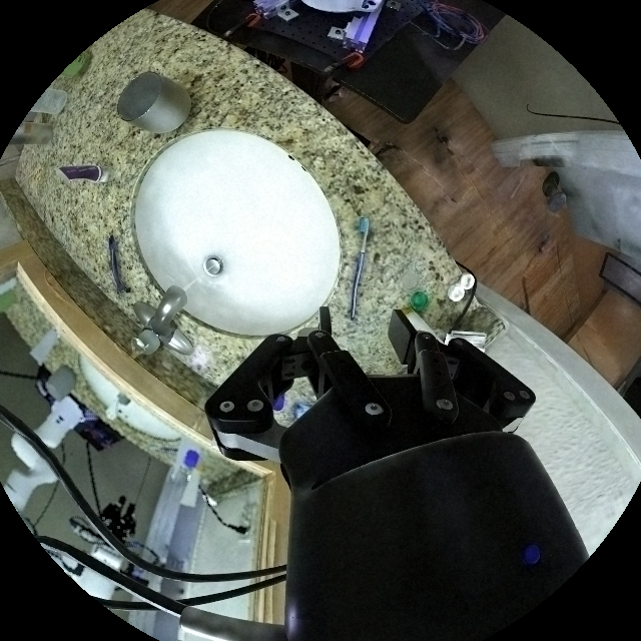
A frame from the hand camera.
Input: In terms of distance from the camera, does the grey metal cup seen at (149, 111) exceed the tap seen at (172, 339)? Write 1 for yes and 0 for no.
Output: 0
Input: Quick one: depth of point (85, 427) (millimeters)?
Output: 236 millimeters.
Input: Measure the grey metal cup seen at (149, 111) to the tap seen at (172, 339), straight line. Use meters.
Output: 0.404 meters.
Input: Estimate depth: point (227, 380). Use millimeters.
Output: 87 millimeters.
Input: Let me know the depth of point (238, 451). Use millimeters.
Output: 79 millimeters.
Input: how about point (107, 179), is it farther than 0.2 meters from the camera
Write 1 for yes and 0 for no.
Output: 1
